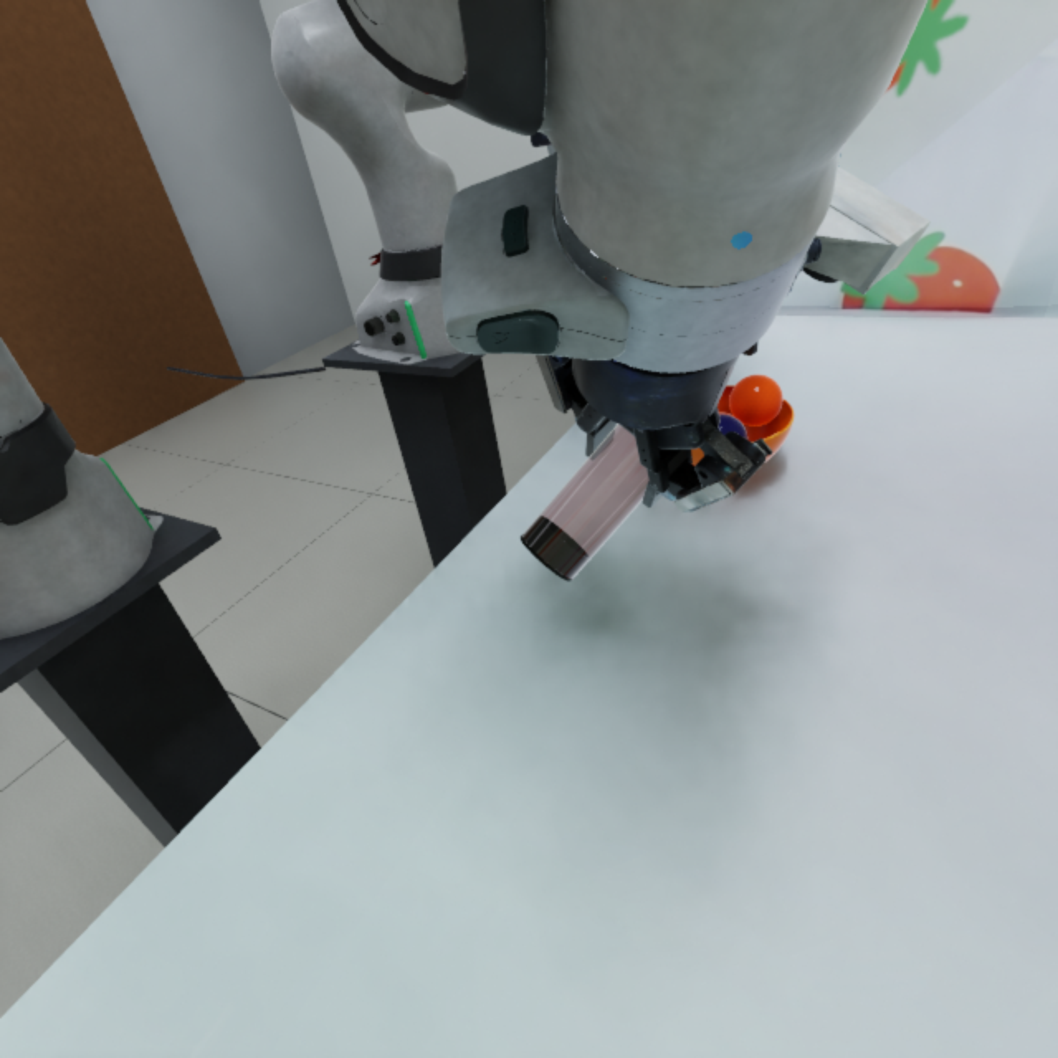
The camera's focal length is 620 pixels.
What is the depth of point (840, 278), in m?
0.257
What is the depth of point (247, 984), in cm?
26.6
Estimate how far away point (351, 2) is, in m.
0.188
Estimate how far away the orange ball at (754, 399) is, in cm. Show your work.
True size ≈ 4.1 cm
Edges: (732, 388), (778, 411)
Size in the image = √((778 - 732)² + (411 - 388)²) = 51 px
Distance from the camera = focal length · true size / size in the image = 620 · 4.1 / 51 = 49.8 cm
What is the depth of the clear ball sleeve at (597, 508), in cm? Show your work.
True size ≈ 4.4 cm
Edges: (568, 482), (619, 527)
Size in the image = √((619 - 568)² + (527 - 482)²) = 68 px
Distance from the camera = focal length · true size / size in the image = 620 · 4.4 / 68 = 40.1 cm
